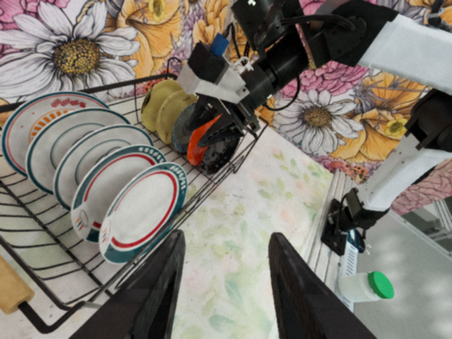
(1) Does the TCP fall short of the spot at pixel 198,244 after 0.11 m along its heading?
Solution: Yes.
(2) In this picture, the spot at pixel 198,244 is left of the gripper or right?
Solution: left
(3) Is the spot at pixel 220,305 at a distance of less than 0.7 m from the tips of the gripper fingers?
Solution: Yes.
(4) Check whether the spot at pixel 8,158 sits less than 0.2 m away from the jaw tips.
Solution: No.
